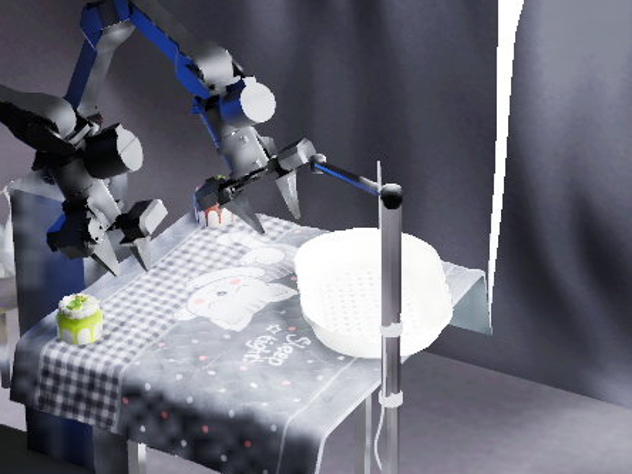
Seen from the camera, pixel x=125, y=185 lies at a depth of 3.78 meters.
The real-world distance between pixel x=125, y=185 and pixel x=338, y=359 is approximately 0.69 meters.
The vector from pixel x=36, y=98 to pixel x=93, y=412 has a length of 0.47 meters.
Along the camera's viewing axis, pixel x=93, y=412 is 3.25 meters out.
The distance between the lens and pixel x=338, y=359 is 3.25 meters.
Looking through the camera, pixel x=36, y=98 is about 3.10 meters away.
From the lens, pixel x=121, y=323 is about 3.33 meters away.
